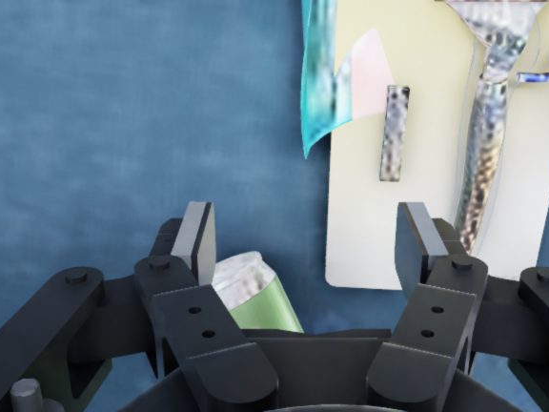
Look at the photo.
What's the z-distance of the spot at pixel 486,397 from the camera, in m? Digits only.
0.123

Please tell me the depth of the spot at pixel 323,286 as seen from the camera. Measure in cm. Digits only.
32.3

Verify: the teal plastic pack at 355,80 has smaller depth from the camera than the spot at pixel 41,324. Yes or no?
No

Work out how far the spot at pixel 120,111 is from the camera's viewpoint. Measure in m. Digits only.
0.313

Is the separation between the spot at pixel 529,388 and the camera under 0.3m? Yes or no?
Yes

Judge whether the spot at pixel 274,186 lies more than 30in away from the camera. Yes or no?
No

